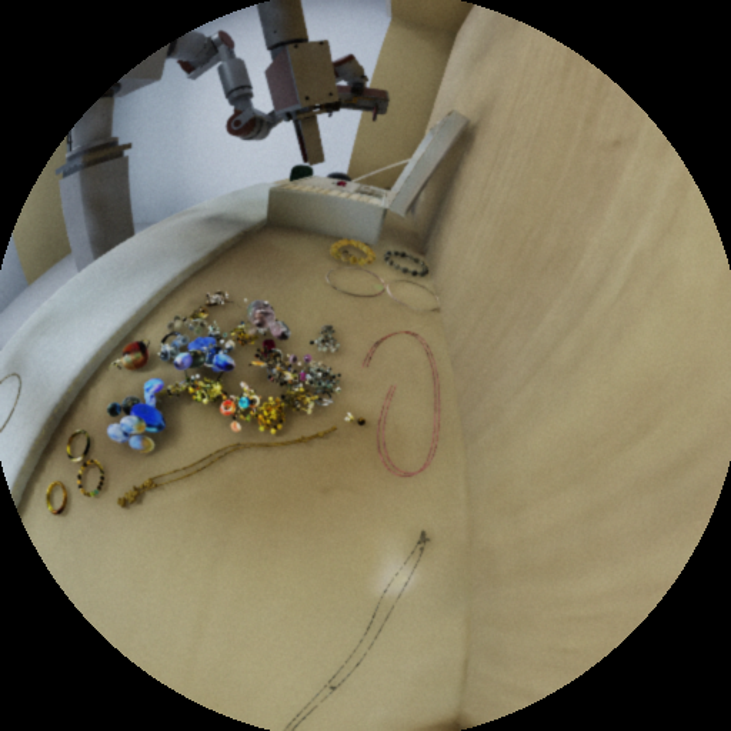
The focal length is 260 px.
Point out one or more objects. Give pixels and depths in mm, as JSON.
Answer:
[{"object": "dark beaded earring", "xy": [270, 357], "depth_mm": 144}, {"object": "white jewelry box", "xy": [340, 217], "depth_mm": 315}, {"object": "blue earring", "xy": [133, 406], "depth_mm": 96}, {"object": "gold chain necklace", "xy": [149, 484], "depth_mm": 84}, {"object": "multicolored beaded earring", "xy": [253, 394], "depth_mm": 130}]

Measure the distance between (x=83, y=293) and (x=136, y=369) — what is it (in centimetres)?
14.8

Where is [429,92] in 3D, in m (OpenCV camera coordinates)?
(0.227, -0.977, 0.538)

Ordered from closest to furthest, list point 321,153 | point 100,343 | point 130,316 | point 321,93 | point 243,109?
point 100,343, point 130,316, point 321,93, point 321,153, point 243,109

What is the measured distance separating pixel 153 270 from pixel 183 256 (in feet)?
0.12

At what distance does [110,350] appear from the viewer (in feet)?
0.41

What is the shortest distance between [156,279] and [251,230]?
0.532 feet

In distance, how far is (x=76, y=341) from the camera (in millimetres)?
107

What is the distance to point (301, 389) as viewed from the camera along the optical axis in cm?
14.4

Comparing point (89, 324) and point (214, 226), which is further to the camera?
point (214, 226)

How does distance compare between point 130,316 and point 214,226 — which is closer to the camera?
point 130,316

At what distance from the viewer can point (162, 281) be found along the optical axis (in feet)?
0.57

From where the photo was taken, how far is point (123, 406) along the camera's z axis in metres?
0.09

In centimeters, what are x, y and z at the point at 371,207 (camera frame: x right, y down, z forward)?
(0.9, -20.9, 30.2)

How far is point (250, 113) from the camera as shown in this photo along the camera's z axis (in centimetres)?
38.3

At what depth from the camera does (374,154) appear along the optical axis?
2.466ft

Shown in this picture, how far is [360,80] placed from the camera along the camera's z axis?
37.8 cm

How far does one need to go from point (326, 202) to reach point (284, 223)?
0.07 meters
